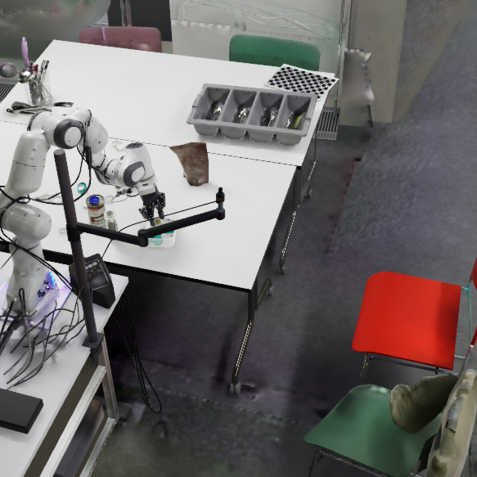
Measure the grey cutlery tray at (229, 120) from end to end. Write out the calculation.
True size ≈ 52.7 cm
Edge pixels: (192, 108), (310, 120)
Size in the image = √((310 − 192)² + (120 − 108)²) = 119 px
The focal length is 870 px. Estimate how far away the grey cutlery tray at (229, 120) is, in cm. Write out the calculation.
Depth = focal length × true size / size in the image = 870 × 52.7 / 119 = 385.3 cm
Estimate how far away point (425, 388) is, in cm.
282.5
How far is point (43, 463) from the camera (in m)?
3.00
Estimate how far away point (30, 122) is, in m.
2.99
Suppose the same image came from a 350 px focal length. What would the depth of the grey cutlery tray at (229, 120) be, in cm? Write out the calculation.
Depth = focal length × true size / size in the image = 350 × 52.7 / 119 = 155.0 cm
